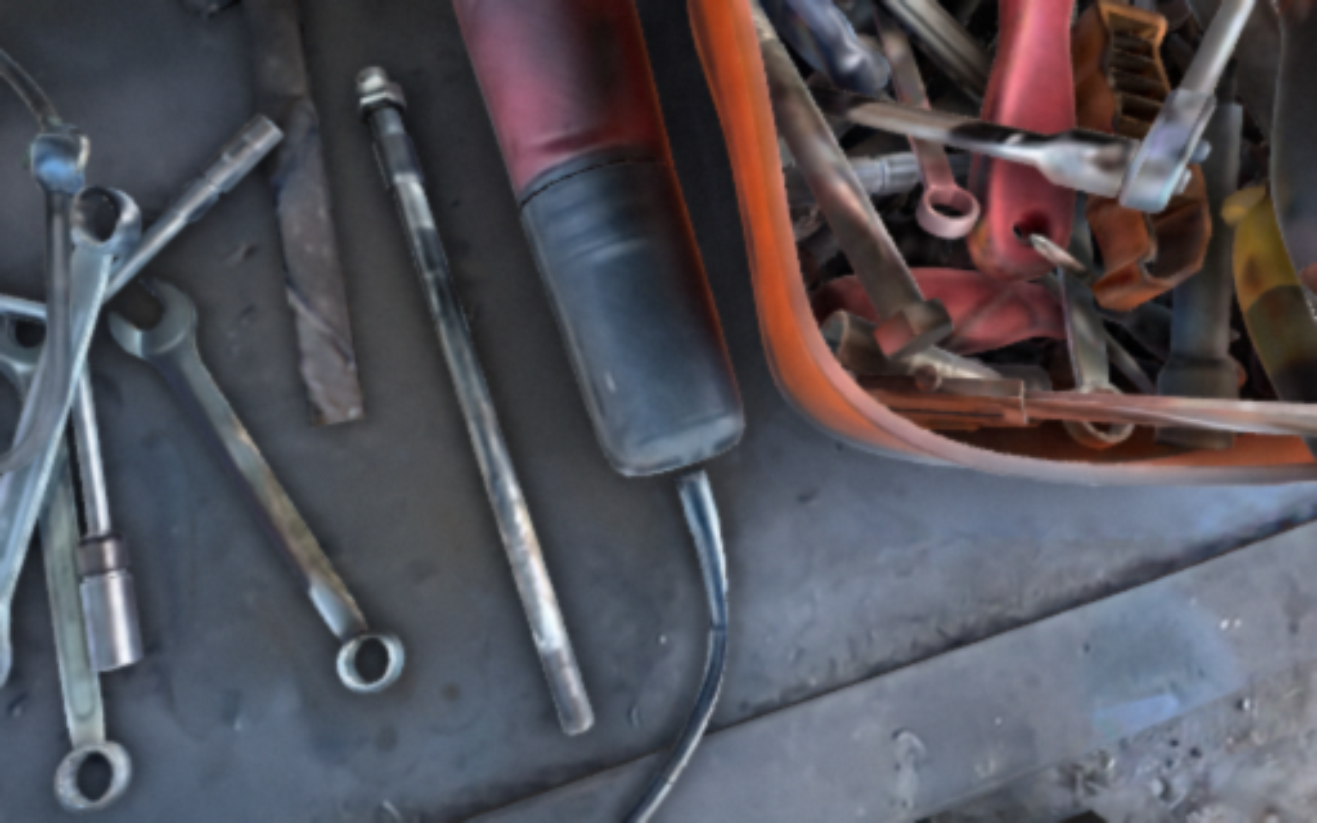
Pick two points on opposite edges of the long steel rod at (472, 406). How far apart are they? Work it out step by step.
True span ≈ 27.8 cm
Endpoints: (368, 67), (573, 735)
Span in the image = √((573 - 368)² + (735 - 67)²) = 699 px
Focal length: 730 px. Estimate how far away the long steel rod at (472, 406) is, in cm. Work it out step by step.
Distance from the camera = focal length × true span / span in the image = 730 × 27.8 / 699 = 29.0 cm
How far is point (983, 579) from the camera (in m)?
0.30
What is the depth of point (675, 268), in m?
0.26
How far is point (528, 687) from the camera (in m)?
0.29
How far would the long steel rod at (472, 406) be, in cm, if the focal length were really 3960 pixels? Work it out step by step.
Distance from the camera = focal length × true span / span in the image = 3960 × 27.8 / 699 = 157.5 cm
